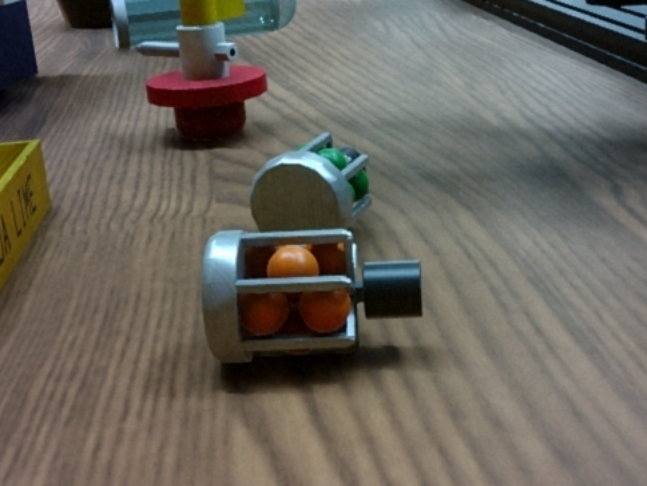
What is the true 3D distance from the bead basket at (281,285) to the stopper at (213,89) in m?
=> 0.232 meters.
What is the true 3D distance from pixel (214,431) to pixel (534,202) in m?
=> 0.165 meters.
What is the true 3D distance from pixel (499,265) to pixel (628,300) in m?
=> 0.042 meters.
What is the true 3D distance from pixel (218,27) to pixel (431,126) in m?
=> 0.100 meters.
What distance is pixel (499,265) from the camera at in m?
=> 0.301 meters.
Can you tell me whether the bead basket at (281,285) or pixel (592,154) is closer to the camera?
=> The bead basket at (281,285).
Could you estimate how far the stopper at (213,89) is from the camera in m?
=> 0.454 meters.
Give me the depth of pixel (218,27). Answer in m.
=> 0.466 meters.
